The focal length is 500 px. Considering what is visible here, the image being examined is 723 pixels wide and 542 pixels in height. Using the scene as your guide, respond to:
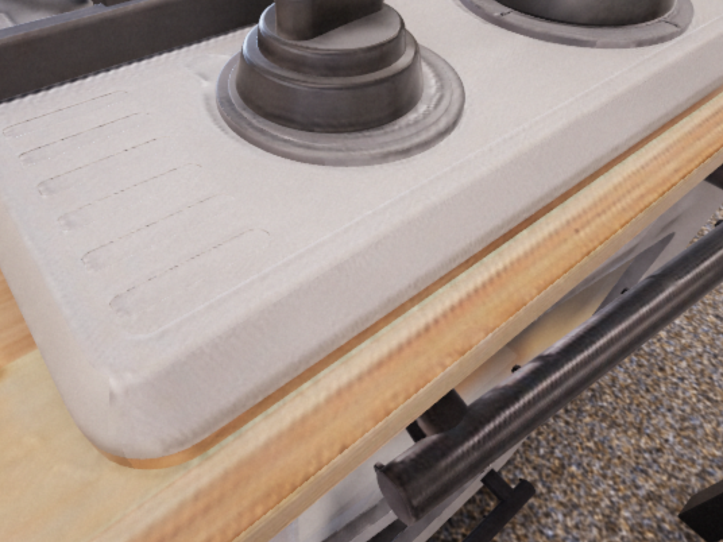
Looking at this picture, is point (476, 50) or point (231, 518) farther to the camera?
point (476, 50)

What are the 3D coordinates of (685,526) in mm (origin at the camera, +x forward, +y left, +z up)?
(593, -344, -273)

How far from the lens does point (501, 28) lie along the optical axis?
12.2 centimetres

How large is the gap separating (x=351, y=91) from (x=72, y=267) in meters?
0.051

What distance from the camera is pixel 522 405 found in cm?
13.6

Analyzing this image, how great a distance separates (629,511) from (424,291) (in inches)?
25.23

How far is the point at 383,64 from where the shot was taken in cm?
8.4

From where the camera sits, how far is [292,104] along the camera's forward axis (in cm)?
8.3

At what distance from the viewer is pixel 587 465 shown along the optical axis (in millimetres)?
623

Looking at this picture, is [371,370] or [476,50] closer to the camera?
[371,370]

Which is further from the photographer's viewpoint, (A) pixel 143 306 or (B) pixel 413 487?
(B) pixel 413 487

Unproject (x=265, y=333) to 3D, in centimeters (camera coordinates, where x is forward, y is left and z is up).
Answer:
(6.4, 1.3, -0.8)

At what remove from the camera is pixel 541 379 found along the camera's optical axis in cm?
14.1

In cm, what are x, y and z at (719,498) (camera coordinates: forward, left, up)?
(54.2, -34.6, -22.1)

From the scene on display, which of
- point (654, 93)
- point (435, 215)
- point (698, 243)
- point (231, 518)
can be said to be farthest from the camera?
point (698, 243)

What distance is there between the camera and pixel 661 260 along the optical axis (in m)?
0.301

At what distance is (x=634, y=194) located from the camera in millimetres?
104

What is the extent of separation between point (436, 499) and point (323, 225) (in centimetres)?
8.3

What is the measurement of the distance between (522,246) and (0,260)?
0.086m

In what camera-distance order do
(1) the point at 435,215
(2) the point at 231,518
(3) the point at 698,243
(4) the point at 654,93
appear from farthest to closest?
1. (3) the point at 698,243
2. (4) the point at 654,93
3. (1) the point at 435,215
4. (2) the point at 231,518

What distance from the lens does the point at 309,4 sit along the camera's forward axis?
0.077 metres

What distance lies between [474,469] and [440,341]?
6.6 centimetres
